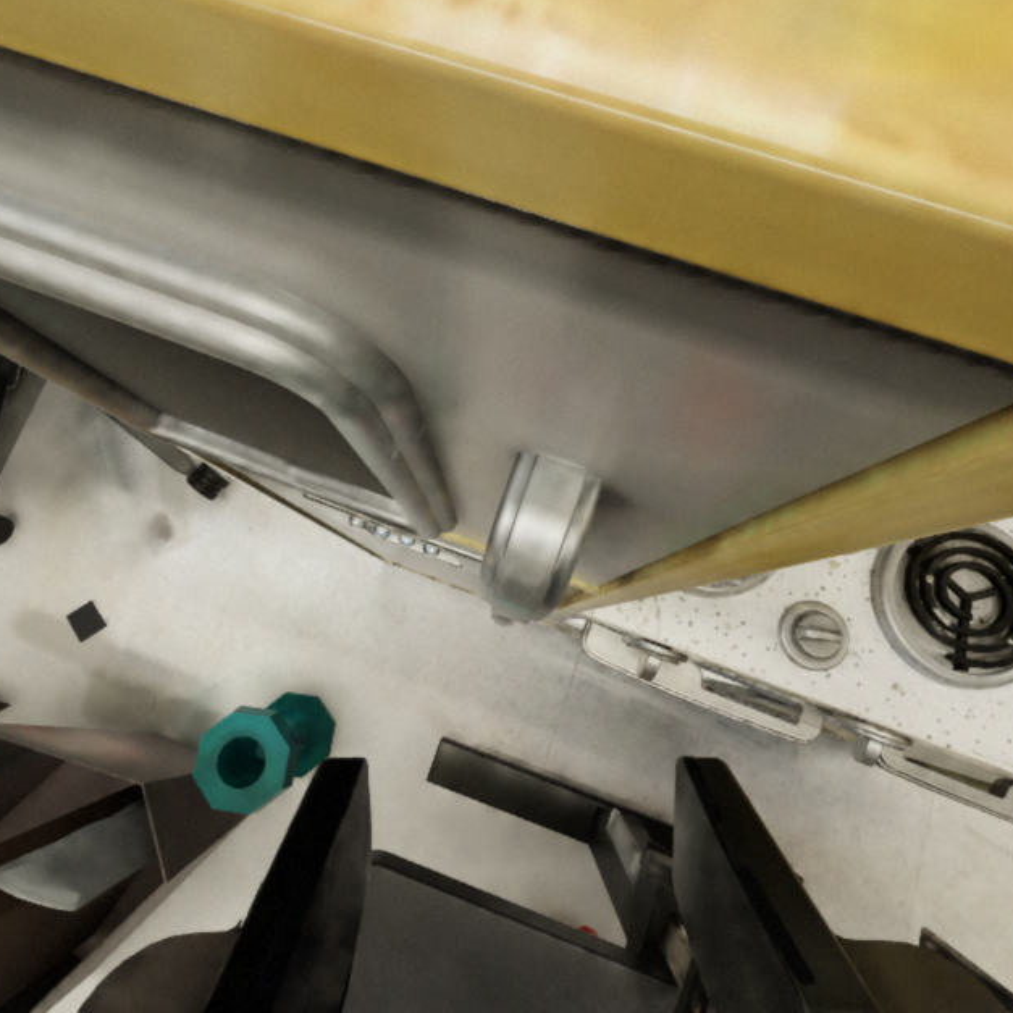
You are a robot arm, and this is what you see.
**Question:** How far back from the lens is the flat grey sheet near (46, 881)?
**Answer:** The camera is 580mm from the flat grey sheet near (46, 881).

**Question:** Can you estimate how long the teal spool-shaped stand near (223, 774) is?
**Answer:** About 237mm.

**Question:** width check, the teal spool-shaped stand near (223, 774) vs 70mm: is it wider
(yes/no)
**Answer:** yes

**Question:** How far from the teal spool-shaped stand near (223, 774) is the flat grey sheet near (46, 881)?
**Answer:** Around 216mm, point to point.

